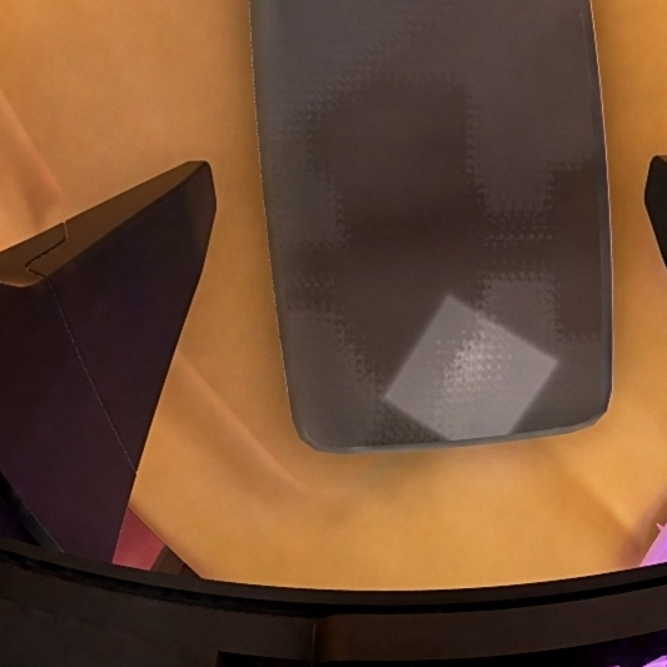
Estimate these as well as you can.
(1) Relative to the camera, is the dark grey phone located at column 437, row 248 nearer than the surface at column 69, row 346? Answer yes or no.
Solution: No
(2) Relative to the camera, is the surface at column 605, row 404 nearer than the surface at column 426, row 1? Answer yes or no.
Solution: No
(3) camera to the surface at column 479, row 198 distance pls
Solution: 11.9 centimetres
(4) the depth at the surface at column 388, row 91?
Solution: 11.4 centimetres
(5) Can you estimate how far the surface at column 282, row 154 is from the dark grey phone located at column 437, row 248?
Solution: 3.8 centimetres
(6) Quick one: depth of the surface at column 282, row 154?
Solution: 12.0 centimetres
(7) How much distance separates the camera from the surface at column 549, row 307?
Solution: 12.5 centimetres
(8) How far is the surface at column 69, row 346 away from the surface at column 388, row 91?
Solution: 8.0 centimetres
